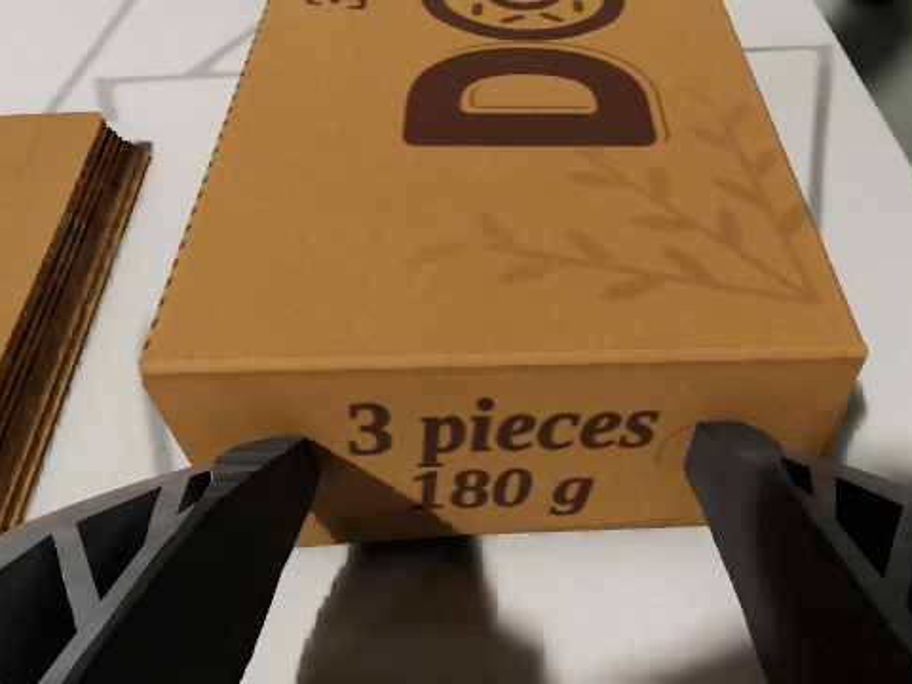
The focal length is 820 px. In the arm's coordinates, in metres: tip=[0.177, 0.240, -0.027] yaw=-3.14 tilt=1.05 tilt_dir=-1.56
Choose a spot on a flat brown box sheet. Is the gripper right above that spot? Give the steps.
Flat brown box sheet: pixel (0, 515)
Where the gripper would land: (509, 556)
Gap right in the picture ≈ -0.089 m
Gap up in the picture ≈ 0.008 m
Picture right, in the arm's axes = (cos(yaw), sin(yaw)) = (cos(-3.14), sin(-3.14)) = (-1.000, -0.002)
Picture up, in the arm's axes = (-sin(yaw), cos(yaw)) = (0.002, -1.000)
Move = gap right × picture right + gap up × picture up = -0.089 × (-1.000, -0.002) + 0.008 × (0.002, -1.000) = (0.089, -0.008) m
New position = tip + move = (0.177, 0.240) + (0.089, -0.008) = (0.266, 0.232) m
Length of the move = √(0.089² + (-0.008)²) = 0.089 m
Lined up (within 0.02 m)? 0.089 ≥ 0.02, so no
